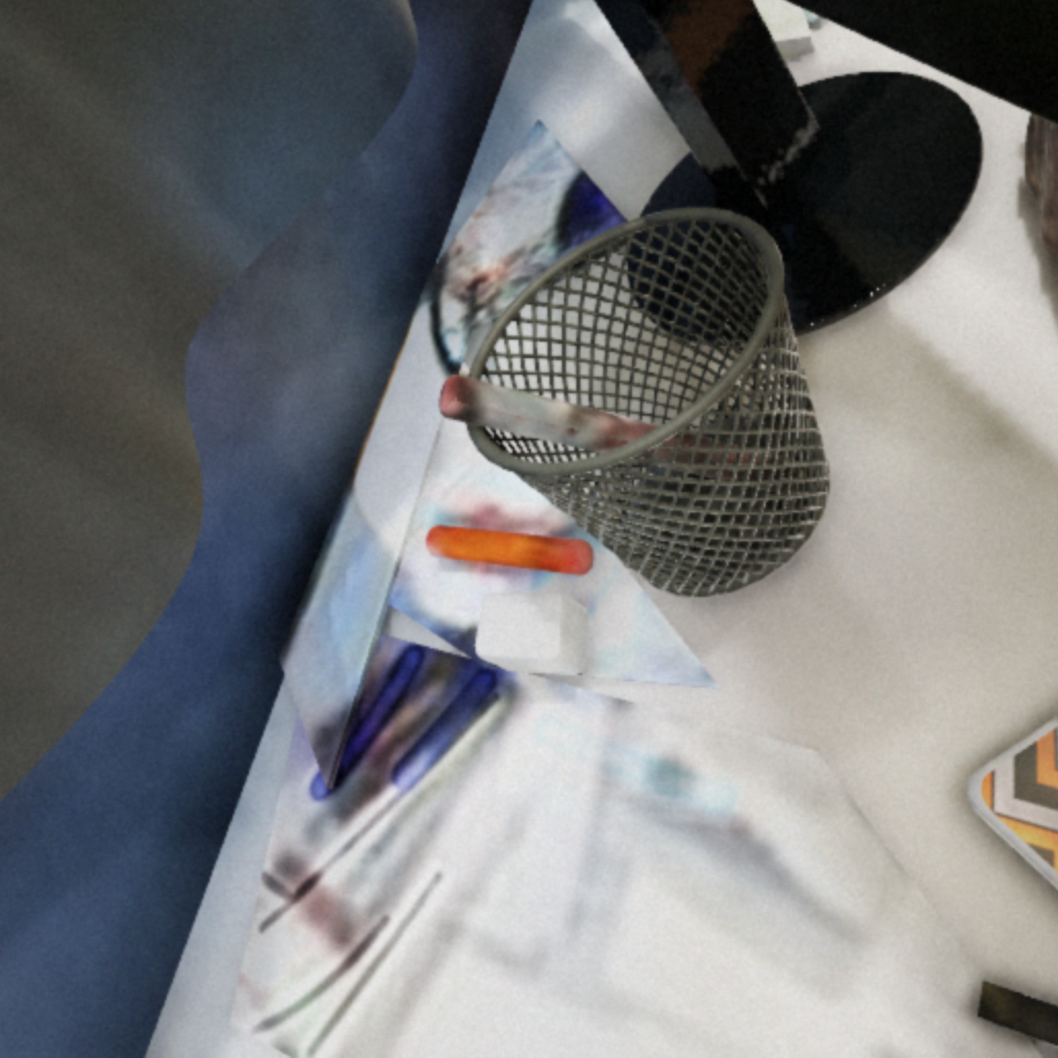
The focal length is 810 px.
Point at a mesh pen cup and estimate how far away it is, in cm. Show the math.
Location: (764, 525)
Edges: (599, 235), (683, 598)
Apparent size = √((683 - 599)² + (598 - 235)²) = 373 px
Actual size ≈ 12.6 cm
Depth = focal length · actual size / apparent size = 810 · 12.6 / 373 = 27.4 cm
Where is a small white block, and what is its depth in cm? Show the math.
Location: (523, 620)
Edges: (477, 629), (586, 635)
Apparent size = √((586 - 477)² + (635 - 629)²) = 109 px
Actual size ≈ 3.9 cm
Depth = focal length · actual size / apparent size = 810 · 3.9 / 109 = 29.0 cm
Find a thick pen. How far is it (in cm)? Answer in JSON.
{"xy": [513, 410], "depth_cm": 23.6}
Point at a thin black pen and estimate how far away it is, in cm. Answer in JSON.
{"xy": [993, 1007], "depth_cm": 19.1}
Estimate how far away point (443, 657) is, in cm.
32.4
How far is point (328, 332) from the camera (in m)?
0.416
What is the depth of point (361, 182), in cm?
45.0
